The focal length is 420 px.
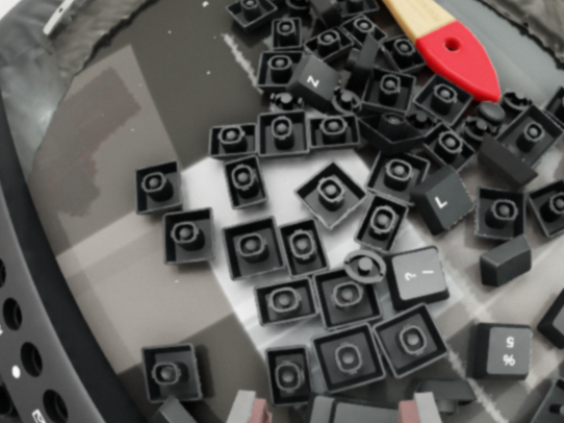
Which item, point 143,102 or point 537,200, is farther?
point 143,102

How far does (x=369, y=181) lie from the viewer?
13.4cm

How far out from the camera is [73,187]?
15.5cm

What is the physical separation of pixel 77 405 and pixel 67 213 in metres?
0.077

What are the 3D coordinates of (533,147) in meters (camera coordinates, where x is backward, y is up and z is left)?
(-0.130, 0.021, -0.090)

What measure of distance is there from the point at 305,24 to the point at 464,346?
14.3 centimetres

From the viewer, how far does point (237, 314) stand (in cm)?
13.1

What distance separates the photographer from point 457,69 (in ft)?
0.459

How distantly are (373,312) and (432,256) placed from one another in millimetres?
24

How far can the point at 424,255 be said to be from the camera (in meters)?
0.119

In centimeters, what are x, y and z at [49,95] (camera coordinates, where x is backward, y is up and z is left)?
(-17.4, 4.9, 11.3)

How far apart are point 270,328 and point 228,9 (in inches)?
5.23

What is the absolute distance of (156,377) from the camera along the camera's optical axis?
0.382 feet

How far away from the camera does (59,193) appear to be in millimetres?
155

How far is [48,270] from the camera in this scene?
13.3 cm

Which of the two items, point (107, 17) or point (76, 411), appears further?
point (107, 17)

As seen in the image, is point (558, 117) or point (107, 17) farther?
point (107, 17)
